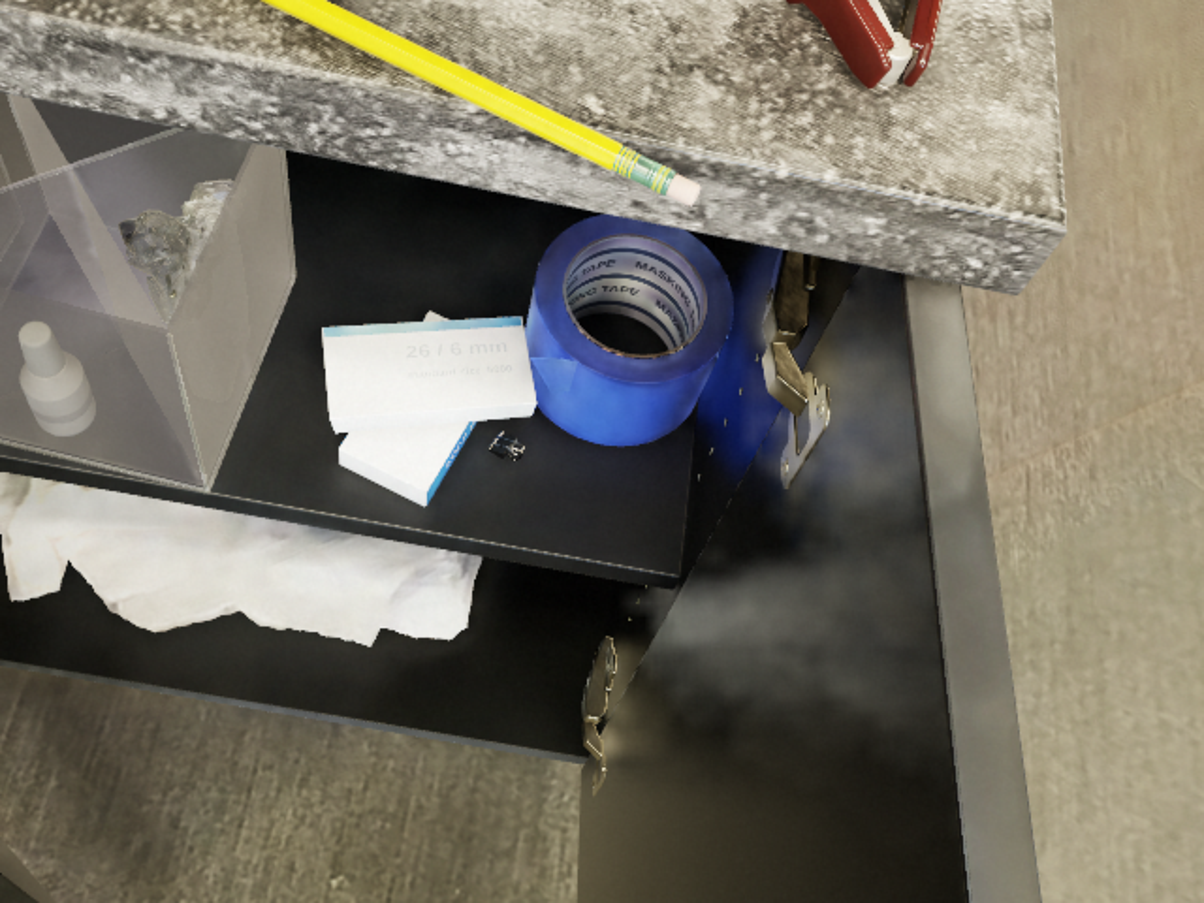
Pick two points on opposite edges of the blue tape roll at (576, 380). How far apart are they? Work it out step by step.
Physical size ≈ 10.5 cm
Edge pixels: (528, 314), (720, 352)
Size in pixels = √((720 - 528)² + (352 - 314)²) = 196 px
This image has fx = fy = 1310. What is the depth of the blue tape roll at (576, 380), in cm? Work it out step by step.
Distance from the camera = focal length × physical size / size in pixels = 1310 × 10.5 / 196 = 70.2 cm
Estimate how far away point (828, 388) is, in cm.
47.3
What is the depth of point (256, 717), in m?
1.117
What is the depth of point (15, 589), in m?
0.951
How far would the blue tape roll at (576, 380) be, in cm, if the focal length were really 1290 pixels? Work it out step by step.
Distance from the camera = focal length × physical size / size in pixels = 1290 × 10.5 / 196 = 69.1 cm
